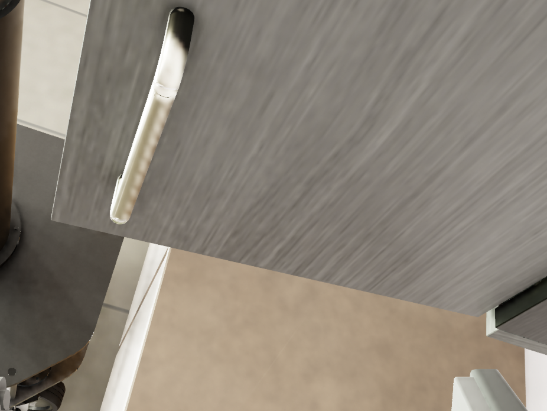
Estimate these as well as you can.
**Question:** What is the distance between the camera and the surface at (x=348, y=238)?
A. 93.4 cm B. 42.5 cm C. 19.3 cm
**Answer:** B

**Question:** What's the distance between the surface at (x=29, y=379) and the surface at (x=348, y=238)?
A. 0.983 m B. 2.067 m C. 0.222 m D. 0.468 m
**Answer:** A

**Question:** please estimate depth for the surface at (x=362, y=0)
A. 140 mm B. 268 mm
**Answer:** B

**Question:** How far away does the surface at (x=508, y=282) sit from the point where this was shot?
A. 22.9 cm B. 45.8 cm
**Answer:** B

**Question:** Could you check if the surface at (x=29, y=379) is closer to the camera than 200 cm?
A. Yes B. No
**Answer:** A

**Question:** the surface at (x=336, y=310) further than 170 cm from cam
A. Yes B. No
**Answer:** B

